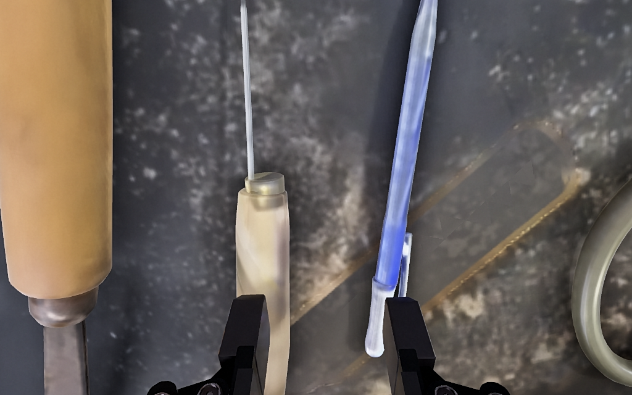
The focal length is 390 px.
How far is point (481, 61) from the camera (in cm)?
13.7
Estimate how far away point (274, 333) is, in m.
0.14
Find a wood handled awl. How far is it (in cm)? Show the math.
Location: (253, 276)
Edge pixels: (238, 197), (287, 197)
Apparent span = 287 - 238 = 49 px
Physical span: about 1.7 cm
Distance = focal length * physical span / apparent span = 390 * 1.7 / 49 = 13.5 cm
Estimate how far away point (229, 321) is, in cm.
9.6
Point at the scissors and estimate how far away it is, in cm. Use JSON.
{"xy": [584, 323], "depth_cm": 15.3}
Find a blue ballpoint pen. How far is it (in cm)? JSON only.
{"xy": [398, 197], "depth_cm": 13.9}
